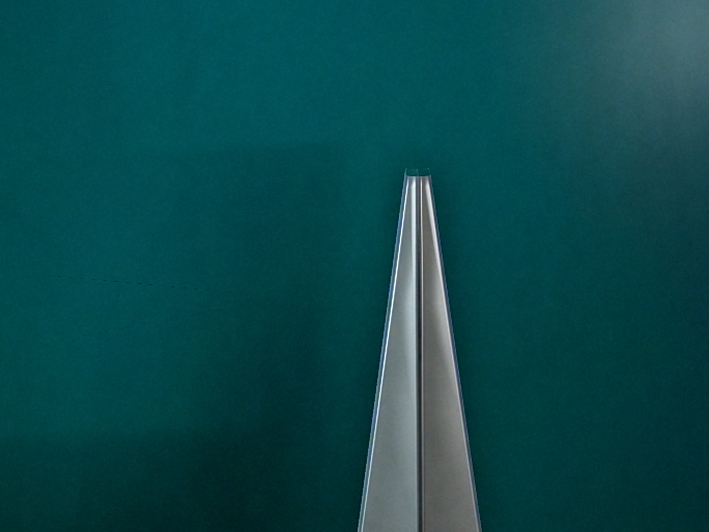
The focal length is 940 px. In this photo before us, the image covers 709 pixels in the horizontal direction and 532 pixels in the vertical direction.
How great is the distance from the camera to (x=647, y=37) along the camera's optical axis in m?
0.110

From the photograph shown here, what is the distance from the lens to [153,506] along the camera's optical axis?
130 mm

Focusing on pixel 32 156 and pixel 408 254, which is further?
pixel 32 156

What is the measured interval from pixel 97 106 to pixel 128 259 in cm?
2.0

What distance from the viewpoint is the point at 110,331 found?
124 mm

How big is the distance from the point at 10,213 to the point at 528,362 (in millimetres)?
69

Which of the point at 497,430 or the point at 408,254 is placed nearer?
the point at 408,254

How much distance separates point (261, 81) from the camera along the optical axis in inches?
4.49

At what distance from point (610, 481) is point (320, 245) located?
5.0 cm

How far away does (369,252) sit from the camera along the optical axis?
0.389ft

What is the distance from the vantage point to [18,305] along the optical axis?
0.405 feet

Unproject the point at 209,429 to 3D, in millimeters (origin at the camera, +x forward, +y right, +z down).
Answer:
(126, -19, 22)

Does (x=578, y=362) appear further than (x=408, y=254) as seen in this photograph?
Yes

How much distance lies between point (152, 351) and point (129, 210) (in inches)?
0.74

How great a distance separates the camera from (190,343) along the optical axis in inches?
4.86

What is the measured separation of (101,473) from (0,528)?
0.017 meters

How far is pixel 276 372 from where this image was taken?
124 mm

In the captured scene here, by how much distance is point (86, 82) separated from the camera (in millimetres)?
115

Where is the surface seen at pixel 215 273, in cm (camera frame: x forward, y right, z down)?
(12.1, -1.8, 0.1)

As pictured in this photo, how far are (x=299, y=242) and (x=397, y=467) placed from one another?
0.122 feet

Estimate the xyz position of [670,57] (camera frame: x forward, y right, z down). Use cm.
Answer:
(11.0, 3.8, -2.5)
